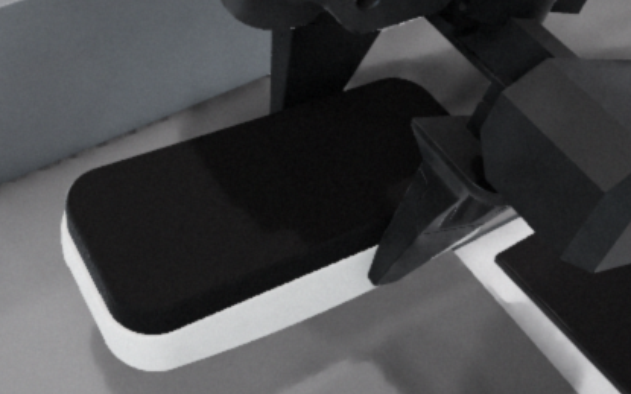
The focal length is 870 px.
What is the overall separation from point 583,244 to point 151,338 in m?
0.118

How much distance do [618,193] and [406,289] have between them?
0.183 metres

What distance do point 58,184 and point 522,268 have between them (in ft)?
0.663

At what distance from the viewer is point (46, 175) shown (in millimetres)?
394

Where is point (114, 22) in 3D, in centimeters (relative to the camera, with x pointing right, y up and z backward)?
(-8.2, 7.2, -36.4)

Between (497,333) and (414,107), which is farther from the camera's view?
(497,333)

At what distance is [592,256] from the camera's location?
17.6 centimetres

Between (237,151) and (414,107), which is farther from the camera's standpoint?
(414,107)

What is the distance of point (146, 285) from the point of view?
23.3 cm

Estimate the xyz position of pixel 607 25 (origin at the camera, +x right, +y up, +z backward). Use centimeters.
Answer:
(15.7, 9.3, -45.6)

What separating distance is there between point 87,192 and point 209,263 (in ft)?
0.142

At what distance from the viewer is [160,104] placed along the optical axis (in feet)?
1.334

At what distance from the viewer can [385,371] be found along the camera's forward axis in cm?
32.2

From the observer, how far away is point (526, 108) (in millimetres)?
182

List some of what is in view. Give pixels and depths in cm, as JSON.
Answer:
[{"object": "whiteboard eraser", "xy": [242, 263], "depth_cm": 24.0}]

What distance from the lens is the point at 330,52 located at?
286 mm

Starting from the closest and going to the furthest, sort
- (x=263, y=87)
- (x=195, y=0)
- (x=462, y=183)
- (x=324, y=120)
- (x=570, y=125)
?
(x=570, y=125) < (x=462, y=183) < (x=324, y=120) < (x=195, y=0) < (x=263, y=87)

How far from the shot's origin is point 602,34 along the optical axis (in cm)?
45.1
